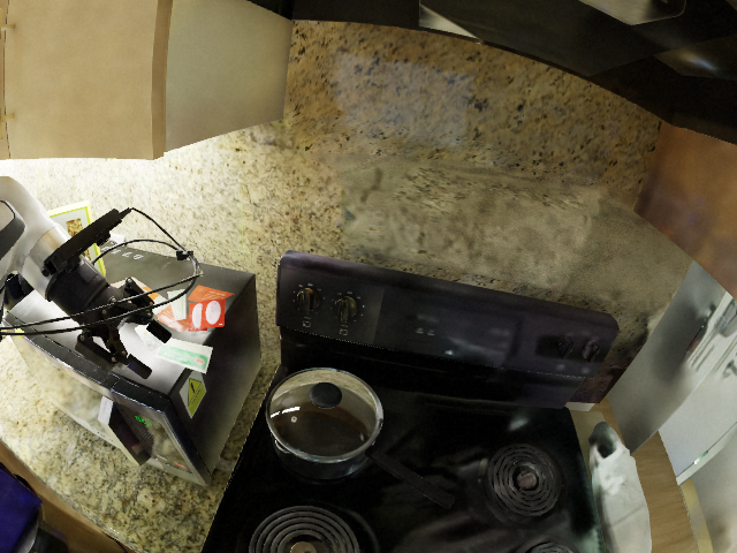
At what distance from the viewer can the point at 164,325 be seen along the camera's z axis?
46.6 cm

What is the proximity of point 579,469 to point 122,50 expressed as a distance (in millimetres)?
1032

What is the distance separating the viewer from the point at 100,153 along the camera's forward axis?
0.26m

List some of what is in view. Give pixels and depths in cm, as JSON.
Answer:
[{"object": "cookware", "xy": [337, 414], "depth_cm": 50.6}, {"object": "packet", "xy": [166, 318], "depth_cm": 47.7}, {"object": "pot", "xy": [305, 467], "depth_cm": 47.3}]

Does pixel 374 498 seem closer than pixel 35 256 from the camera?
No

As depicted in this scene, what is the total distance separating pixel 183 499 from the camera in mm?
459

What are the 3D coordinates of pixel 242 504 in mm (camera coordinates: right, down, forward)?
(-216, 390, 443)

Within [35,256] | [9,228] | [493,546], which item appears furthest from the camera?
[493,546]

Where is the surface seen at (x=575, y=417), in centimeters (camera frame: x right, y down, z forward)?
(58.8, 40.1, 74.9)

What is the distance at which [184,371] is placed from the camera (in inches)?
15.87

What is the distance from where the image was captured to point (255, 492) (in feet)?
1.53

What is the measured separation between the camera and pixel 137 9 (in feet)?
0.58

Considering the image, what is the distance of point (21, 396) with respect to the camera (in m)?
0.48

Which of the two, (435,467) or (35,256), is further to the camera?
(435,467)

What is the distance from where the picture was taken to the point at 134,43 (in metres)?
0.20

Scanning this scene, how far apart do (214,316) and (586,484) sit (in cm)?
83.5

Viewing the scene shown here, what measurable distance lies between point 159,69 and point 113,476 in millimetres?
719

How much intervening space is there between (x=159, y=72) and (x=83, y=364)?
0.42 m
